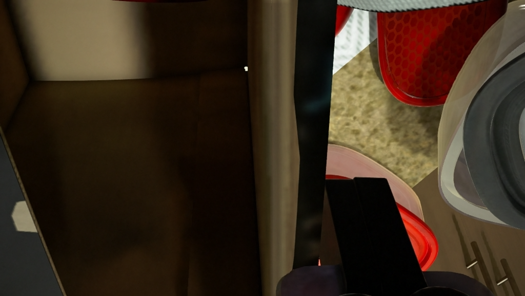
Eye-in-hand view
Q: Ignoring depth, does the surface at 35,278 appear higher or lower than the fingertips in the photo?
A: The surface at 35,278 is lower in the photo.
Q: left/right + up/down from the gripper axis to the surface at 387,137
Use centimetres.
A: To center the surface at 387,137 on the tool axis, the gripper moves 8.8 centimeters to the right and 14.4 centimeters down.
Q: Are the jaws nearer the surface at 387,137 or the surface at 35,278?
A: My pick is the surface at 35,278.
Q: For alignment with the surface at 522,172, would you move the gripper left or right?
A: Right, judging by the image.
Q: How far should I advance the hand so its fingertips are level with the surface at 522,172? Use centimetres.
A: Still 24.1 centimeters.
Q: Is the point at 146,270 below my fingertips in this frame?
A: Yes.
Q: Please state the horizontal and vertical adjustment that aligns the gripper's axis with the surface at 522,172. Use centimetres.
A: Move 16.0 centimeters to the right and 12.2 centimeters down.
